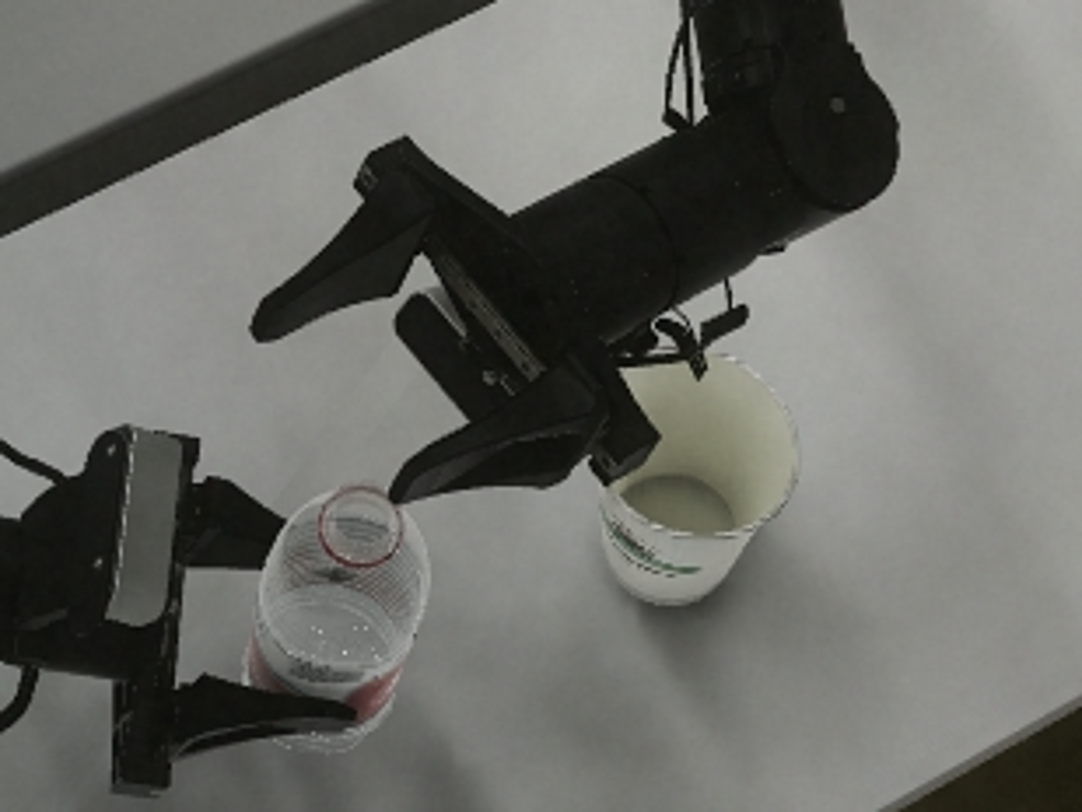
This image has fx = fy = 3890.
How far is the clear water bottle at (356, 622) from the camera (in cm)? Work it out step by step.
Physical size ≈ 6.1 cm
Edges: (259, 590), (412, 641)
Size in the image = √((412 − 259)² + (641 − 590)²) = 161 px
Distance from the camera = focal length × physical size ÷ size in the image = 3890 × 6.1 ÷ 161 = 147.4 cm
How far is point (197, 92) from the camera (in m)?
0.568
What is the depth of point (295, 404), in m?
1.695
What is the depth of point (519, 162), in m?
1.754
